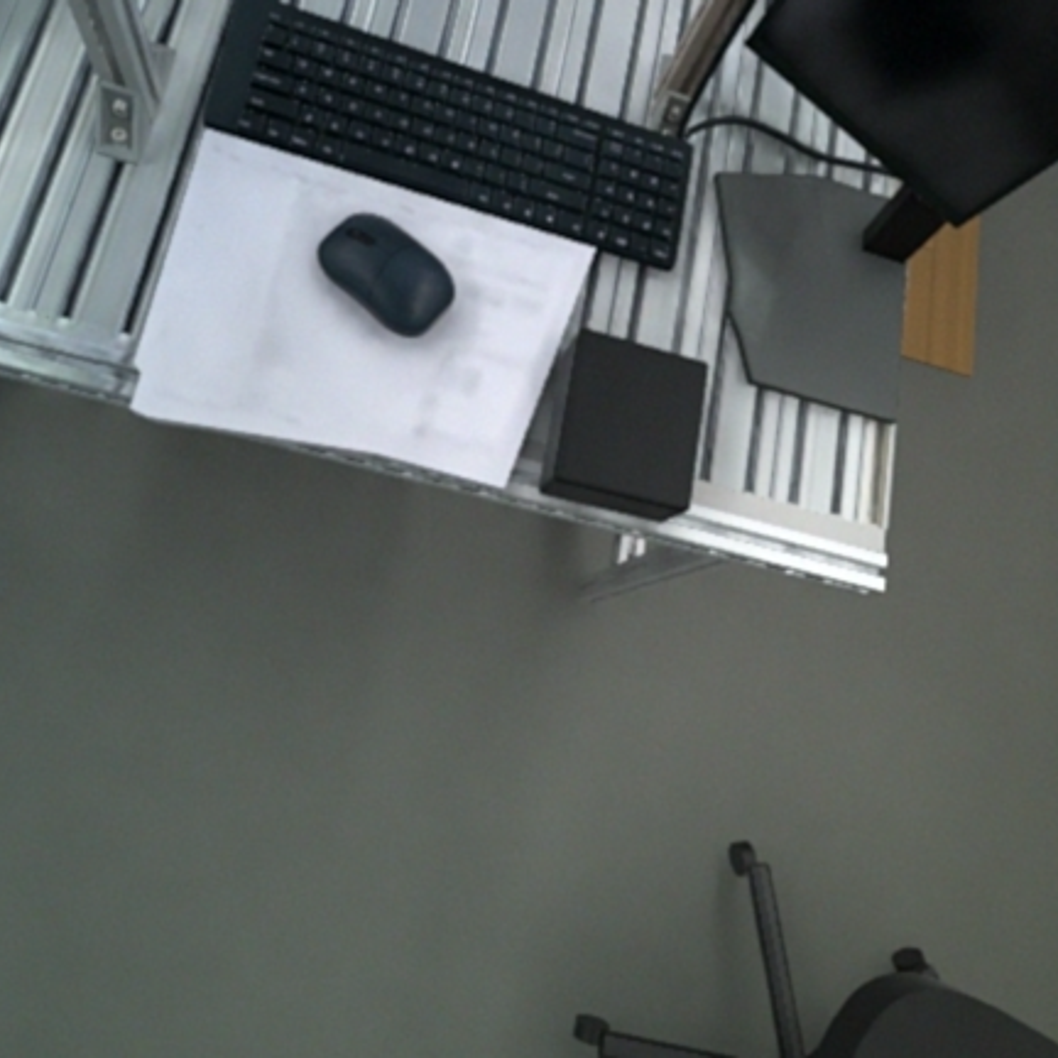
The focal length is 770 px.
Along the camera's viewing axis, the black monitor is 52 cm out.
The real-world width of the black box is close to 11 cm.
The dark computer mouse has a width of 6 cm.
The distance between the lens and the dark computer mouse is 53 cm.
